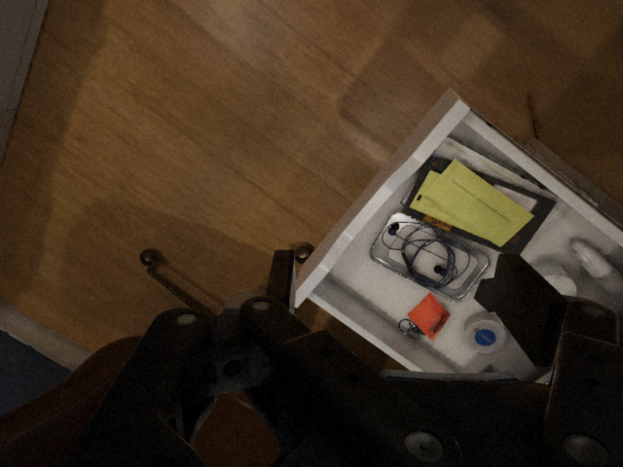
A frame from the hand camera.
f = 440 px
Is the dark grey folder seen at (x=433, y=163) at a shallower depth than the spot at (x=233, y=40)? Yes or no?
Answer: Yes.
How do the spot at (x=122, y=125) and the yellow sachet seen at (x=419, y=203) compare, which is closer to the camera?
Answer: The yellow sachet seen at (x=419, y=203).
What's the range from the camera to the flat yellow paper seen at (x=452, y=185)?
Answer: About 55.0 centimeters.
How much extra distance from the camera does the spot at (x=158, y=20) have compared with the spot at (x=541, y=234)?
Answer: About 56.7 centimeters.
